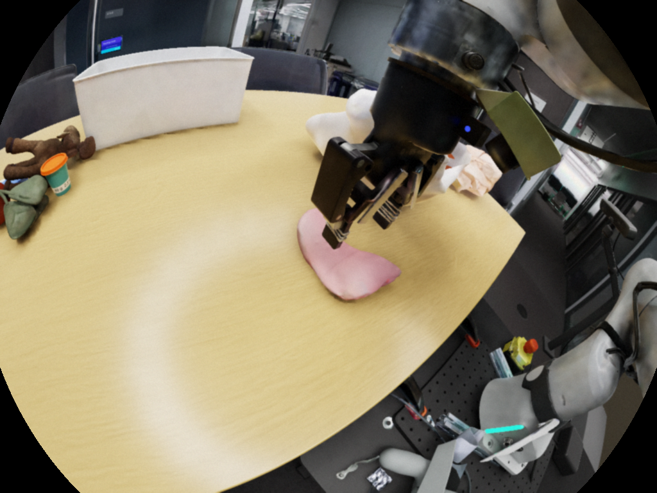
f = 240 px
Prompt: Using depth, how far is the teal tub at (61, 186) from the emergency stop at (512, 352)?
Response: 37.7 inches.

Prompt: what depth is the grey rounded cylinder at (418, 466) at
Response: 8.8 inches.

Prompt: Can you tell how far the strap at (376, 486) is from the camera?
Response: 8.6 inches.

